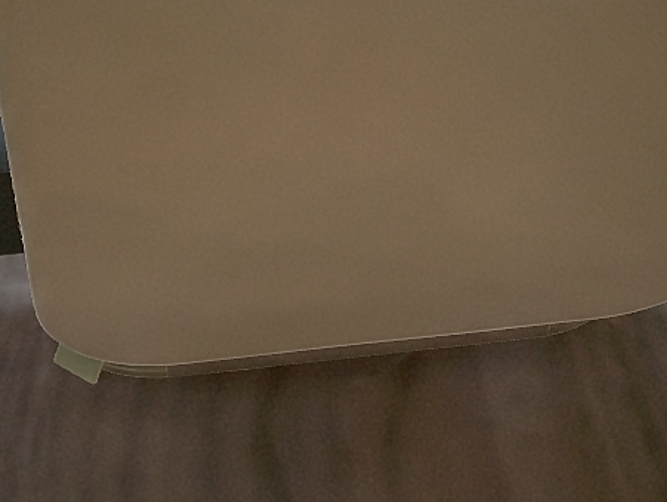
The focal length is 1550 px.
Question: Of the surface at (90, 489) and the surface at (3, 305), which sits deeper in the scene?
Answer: the surface at (3, 305)

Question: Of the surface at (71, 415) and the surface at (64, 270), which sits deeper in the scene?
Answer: the surface at (71, 415)

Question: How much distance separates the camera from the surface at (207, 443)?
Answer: 0.232 meters

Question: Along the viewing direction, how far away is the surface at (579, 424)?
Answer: 0.237 meters

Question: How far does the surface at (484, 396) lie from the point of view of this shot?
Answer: 0.242 meters

